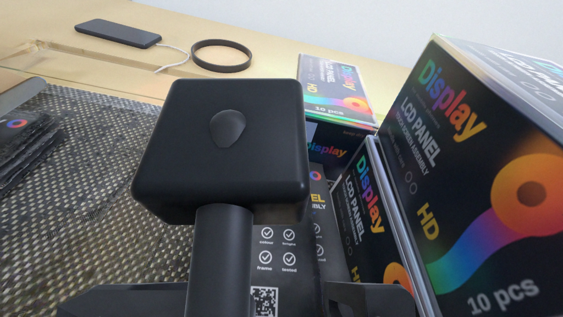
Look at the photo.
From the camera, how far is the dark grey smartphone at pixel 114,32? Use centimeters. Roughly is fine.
49
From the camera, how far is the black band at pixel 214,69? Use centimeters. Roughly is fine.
48
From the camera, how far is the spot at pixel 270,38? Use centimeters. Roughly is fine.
69
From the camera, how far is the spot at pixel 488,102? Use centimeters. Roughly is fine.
12
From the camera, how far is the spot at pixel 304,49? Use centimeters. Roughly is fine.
68
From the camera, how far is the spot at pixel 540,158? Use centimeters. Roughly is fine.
9
